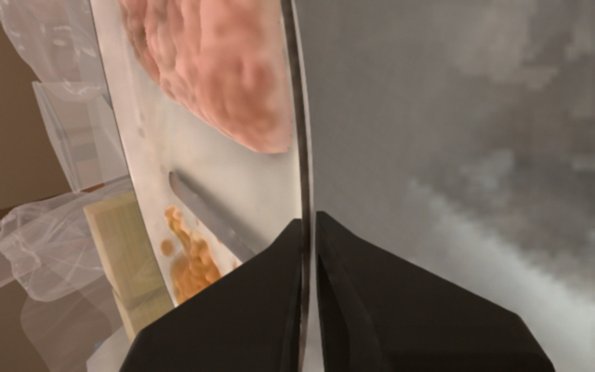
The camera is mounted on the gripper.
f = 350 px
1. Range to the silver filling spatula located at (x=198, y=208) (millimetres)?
205 millimetres
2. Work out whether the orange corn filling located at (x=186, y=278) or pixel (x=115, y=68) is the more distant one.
the orange corn filling located at (x=186, y=278)
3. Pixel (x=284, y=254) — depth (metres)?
0.077 metres
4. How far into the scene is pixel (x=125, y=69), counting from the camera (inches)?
8.5 inches
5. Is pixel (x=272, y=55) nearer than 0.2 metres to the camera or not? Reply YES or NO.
YES
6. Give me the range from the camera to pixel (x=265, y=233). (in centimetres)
16.4 centimetres
